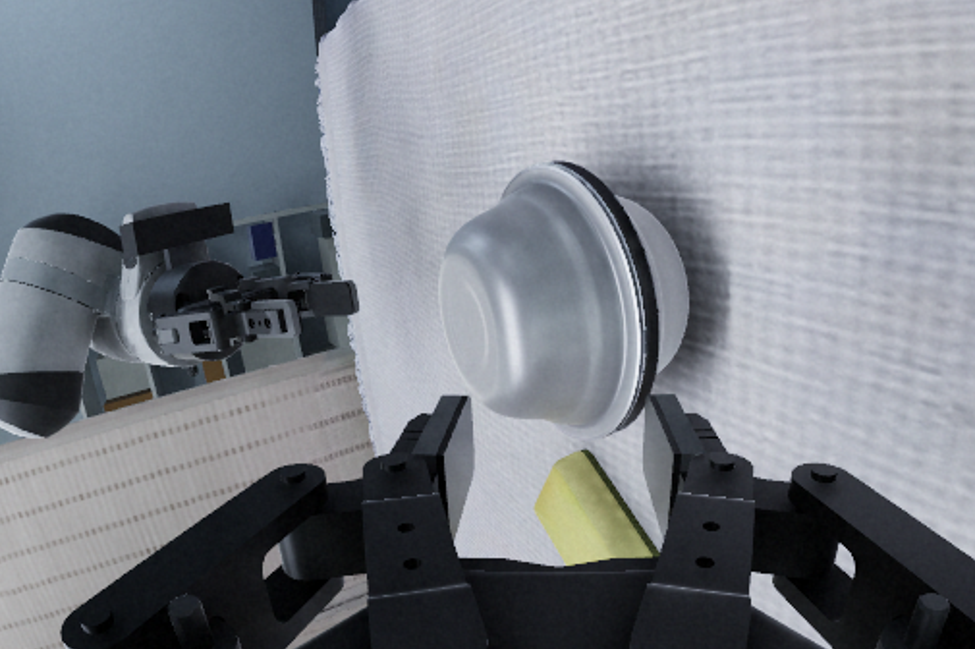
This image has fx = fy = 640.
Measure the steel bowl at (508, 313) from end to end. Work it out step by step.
Real span ~ 13.0 cm
Edges: (512, 178), (564, 434)
Span in the image = sqrt((564 - 512)**2 + (434 - 178)**2) = 261 px
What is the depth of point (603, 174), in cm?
33.0
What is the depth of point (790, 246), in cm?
23.8
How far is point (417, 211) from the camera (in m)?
0.584
